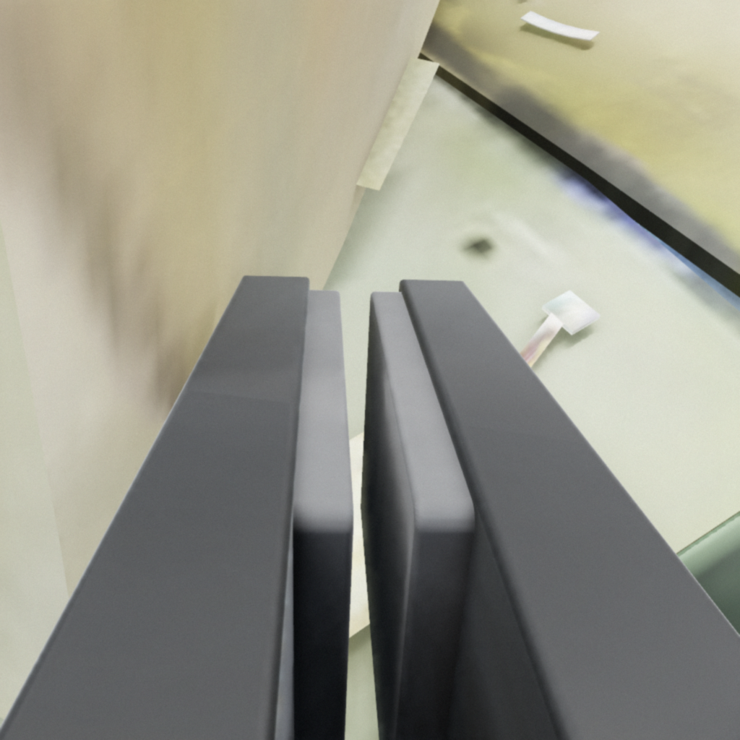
Along the approach direction, how far is the white scrap past the fingertips? Report lengths in centimeters. No need to be exact.
12
Which way is the white scrap, left or right of the gripper jaws?
right
Distance between end-effector fingertips and the point at (502, 105)? Report lengths in centimeters. No need to be exact.
10
fingertips to the point at (512, 117) under 14 cm?
yes
End effector frame, image vertical: up or down toward the white scrap?
up
Along the gripper's pointing direction, would the point at (533, 77) lie beyond a 5 cm advance?
yes
